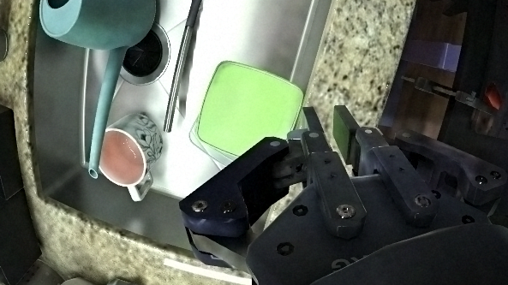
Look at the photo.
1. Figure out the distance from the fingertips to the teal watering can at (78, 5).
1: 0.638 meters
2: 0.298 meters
2
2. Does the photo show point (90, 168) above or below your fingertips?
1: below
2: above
1
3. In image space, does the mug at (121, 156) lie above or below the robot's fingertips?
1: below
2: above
1
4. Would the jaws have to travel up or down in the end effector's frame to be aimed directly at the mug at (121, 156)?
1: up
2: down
2
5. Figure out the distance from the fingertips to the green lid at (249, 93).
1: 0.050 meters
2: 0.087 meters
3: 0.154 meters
3
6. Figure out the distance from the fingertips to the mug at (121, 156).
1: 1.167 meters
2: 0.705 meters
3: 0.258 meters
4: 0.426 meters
4
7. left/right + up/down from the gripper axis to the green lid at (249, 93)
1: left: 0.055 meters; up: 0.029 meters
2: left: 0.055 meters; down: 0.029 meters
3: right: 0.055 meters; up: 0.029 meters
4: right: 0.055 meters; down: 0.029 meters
2
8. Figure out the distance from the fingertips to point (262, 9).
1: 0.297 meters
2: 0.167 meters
1
